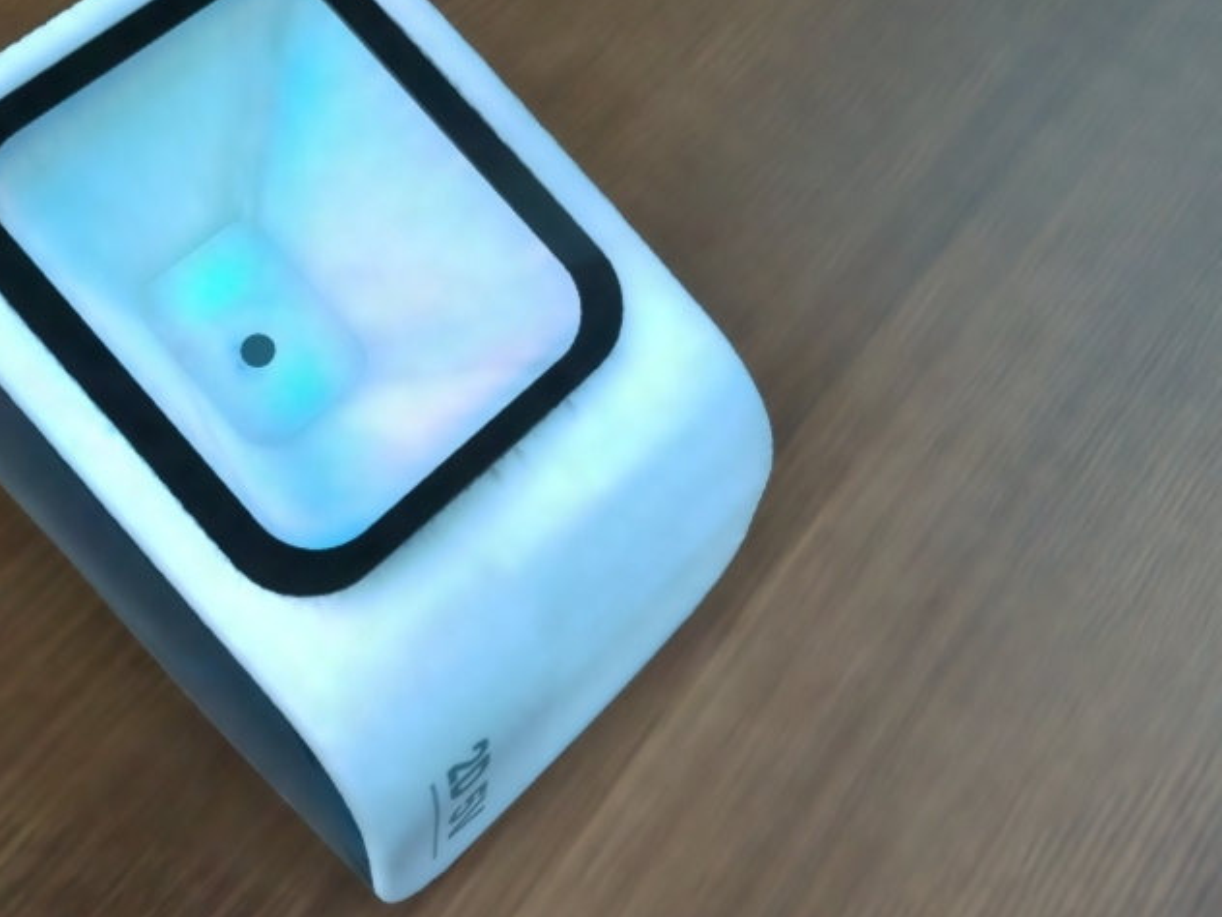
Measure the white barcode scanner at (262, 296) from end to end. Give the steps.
Actual size: about 13.1 cm
Edges: (31, 35), (616, 694)
Apparent size = sqrt((616 - 31)^2 + (694 - 35)^2) = 881 px
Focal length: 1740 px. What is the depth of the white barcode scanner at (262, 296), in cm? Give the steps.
Depth = focal length * actual size / apparent size = 1740 * 13.1 / 881 = 25.9 cm
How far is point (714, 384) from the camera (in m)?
0.261
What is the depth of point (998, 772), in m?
0.289
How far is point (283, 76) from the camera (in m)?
0.271
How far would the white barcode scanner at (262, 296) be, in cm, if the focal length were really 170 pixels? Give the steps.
Depth = focal length * actual size / apparent size = 170 * 13.1 / 881 = 2.5 cm
